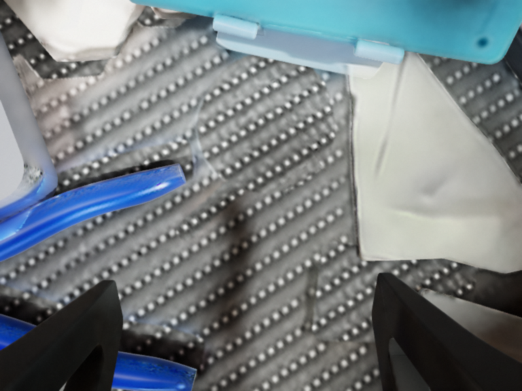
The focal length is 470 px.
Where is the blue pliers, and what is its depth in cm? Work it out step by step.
Location: (66, 214)
Edge pixels: (79, 187), (92, 217)
Size in pixels = sqrt((92 - 79)**2 + (217 - 187)**2) = 33 px
Physical size ~ 1.2 cm
Distance = focal length * physical size / size in pixels = 470 * 1.2 / 33 = 17.1 cm
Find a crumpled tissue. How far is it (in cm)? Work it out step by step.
Location: (453, 182)
Edge pixels: (432, 71), (440, 257)
Size in pixels = sqrt((440 - 432)**2 + (257 - 71)**2) = 186 px
Physical size ~ 7.1 cm
Distance = focal length * physical size / size in pixels = 470 * 7.1 / 186 = 17.9 cm
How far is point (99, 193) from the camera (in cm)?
16.3
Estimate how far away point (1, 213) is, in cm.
16.1
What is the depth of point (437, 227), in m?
0.173
